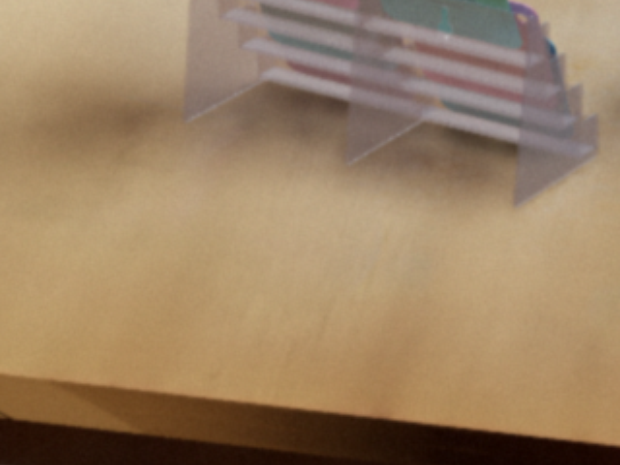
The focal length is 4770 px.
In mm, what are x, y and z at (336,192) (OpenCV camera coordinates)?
(13, -20, 2463)

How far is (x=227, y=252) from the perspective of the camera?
7.799ft

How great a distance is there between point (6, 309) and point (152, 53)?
0.379 meters

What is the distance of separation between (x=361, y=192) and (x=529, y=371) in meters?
0.233

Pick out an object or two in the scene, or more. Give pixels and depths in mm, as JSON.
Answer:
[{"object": "clear card holder", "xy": [475, 78], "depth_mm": 2477}]

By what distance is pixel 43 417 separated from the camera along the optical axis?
2.226m

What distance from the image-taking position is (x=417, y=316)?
2316 millimetres

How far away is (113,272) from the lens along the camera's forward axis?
2345 millimetres

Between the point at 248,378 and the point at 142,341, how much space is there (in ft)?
0.206

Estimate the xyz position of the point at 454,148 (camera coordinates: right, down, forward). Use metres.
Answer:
(0.077, -0.045, 2.534)

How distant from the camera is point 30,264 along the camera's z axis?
234.7 centimetres

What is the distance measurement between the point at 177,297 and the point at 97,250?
2.66 inches

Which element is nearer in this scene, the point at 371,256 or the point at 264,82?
the point at 371,256

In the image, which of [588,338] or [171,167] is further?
[171,167]

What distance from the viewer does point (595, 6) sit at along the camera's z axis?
9.066 feet

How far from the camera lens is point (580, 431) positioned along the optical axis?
2.201 m

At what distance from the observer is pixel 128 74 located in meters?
2.608
